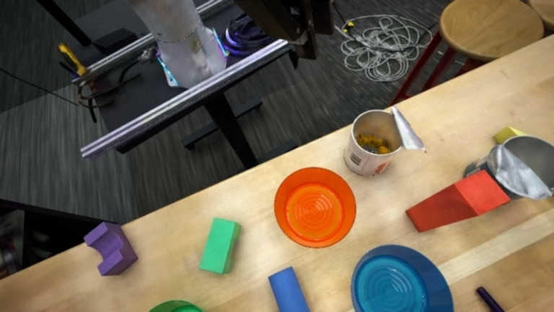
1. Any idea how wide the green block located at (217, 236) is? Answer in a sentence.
I'd say 4.0 cm.
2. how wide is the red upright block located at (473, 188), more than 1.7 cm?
yes
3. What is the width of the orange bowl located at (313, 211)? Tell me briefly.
Maybe 12.2 cm.
